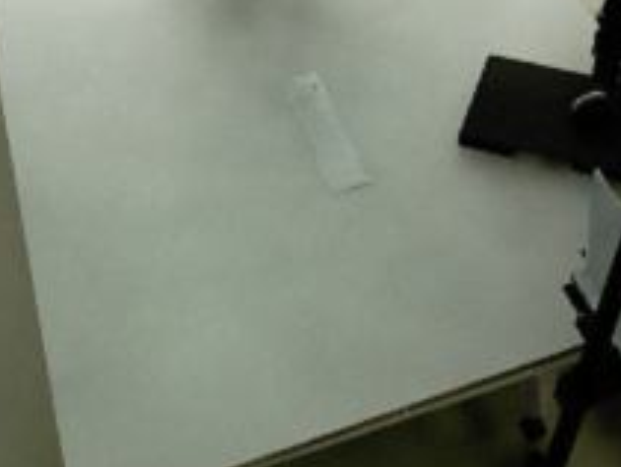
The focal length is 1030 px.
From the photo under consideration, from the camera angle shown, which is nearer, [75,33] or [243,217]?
[243,217]

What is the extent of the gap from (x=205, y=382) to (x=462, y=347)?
42.8cm

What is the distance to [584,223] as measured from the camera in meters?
1.823

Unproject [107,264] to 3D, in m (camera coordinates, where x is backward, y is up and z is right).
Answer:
(-1.835, -0.057, -0.355)

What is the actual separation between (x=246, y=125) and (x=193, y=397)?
0.590 meters

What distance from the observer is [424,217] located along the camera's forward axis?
1.854 meters

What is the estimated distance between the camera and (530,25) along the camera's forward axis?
6.989ft

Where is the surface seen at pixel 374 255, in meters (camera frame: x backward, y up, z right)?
(-1.810, -0.040, 0.112)

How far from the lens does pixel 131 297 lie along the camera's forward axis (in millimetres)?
1790

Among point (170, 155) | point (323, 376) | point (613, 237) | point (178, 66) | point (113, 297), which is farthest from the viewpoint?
point (178, 66)

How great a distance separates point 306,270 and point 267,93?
0.432 metres

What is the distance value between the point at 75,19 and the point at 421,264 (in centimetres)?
93.9

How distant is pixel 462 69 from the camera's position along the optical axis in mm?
2067

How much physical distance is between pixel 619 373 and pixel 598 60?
452mm

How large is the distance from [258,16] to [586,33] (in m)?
0.670

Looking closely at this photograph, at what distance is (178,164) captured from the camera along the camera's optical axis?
77.34 inches

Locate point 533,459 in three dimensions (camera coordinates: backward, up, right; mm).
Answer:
(-2230, -502, 497)

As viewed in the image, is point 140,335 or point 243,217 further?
point 243,217

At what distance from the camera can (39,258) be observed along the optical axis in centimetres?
185.2

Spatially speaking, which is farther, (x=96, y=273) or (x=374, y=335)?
(x=96, y=273)

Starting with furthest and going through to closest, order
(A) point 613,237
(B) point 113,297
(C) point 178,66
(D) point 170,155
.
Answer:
(C) point 178,66 → (D) point 170,155 → (B) point 113,297 → (A) point 613,237

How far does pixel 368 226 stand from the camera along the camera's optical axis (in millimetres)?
1850

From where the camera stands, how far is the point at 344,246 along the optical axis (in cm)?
182.5
